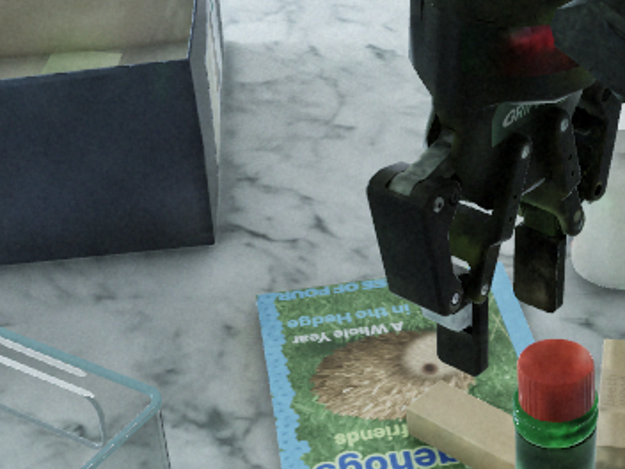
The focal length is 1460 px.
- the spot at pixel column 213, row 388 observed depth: 723 millimetres
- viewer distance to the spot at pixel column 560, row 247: 601 millimetres
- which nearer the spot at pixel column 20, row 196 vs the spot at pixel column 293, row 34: the spot at pixel column 20, row 196
